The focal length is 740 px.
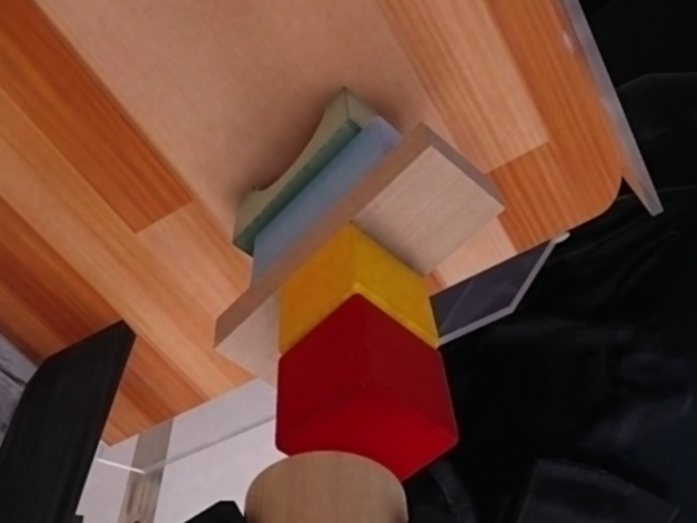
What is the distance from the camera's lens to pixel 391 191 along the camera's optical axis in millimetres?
194

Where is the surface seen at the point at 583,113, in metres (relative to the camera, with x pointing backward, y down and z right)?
(-0.264, -0.052, 0.082)

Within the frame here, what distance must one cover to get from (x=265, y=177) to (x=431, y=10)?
0.082 meters

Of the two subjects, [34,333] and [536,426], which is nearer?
[34,333]

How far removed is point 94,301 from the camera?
11.81 inches

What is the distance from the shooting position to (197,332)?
0.312 metres

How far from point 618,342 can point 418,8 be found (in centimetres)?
23.8

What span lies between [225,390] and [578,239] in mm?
265

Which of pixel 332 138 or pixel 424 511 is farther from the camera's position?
pixel 332 138

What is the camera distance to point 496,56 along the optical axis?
25.0 cm

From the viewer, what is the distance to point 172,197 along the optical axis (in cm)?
27.4

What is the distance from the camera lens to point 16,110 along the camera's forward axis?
252 mm

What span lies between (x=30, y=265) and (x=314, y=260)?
0.146 metres

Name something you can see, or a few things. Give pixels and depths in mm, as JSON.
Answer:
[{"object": "red block", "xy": [336, 391], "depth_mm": 155}, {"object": "natural wood rectangular block", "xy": [442, 214], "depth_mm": 198}, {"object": "green block", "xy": [256, 215], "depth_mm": 248}, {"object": "blue rectangular block", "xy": [324, 190], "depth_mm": 225}]

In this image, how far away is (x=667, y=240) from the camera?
422mm

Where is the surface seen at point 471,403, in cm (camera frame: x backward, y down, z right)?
(-45.1, 8.6, 7.4)

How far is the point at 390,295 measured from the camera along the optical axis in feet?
0.601

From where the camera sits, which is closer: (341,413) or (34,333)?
(341,413)
